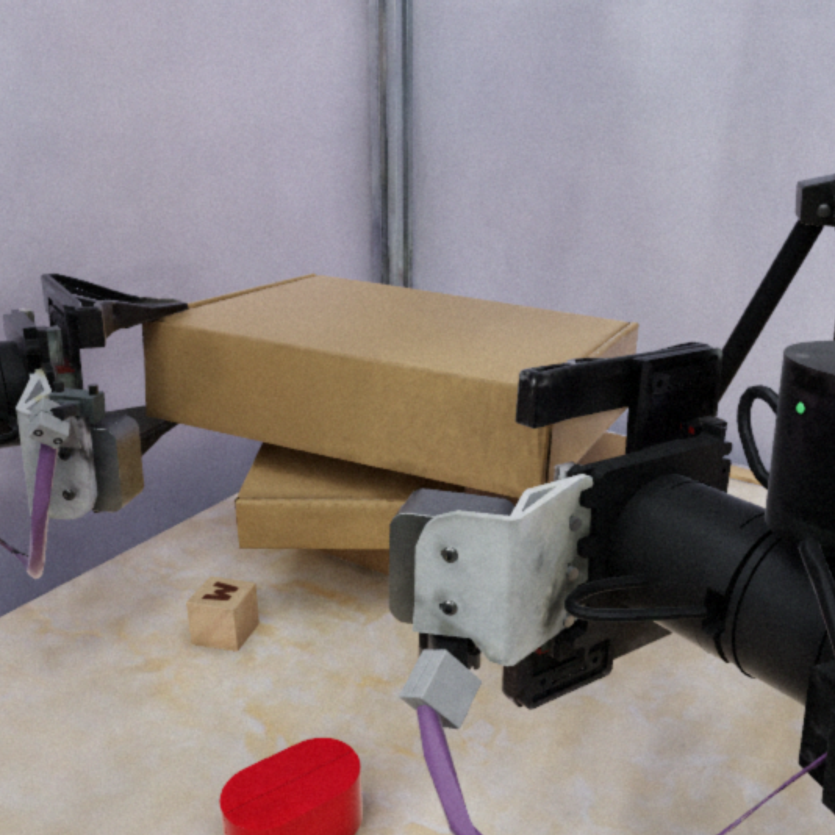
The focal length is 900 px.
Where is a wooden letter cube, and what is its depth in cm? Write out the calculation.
Location: (225, 607)
Endpoints: (186, 608), (259, 619)
Apparent span = √((259 − 186)² + (619 − 608)²) = 74 px
Real span ≈ 4.5 cm
Depth = focal length × real span ÷ apparent span = 900 × 4.5 ÷ 74 = 54.7 cm
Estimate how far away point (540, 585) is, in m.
0.316
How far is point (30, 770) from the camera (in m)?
0.444
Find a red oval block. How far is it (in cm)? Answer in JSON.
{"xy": [308, 810], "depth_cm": 38.8}
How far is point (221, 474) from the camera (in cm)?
79.1
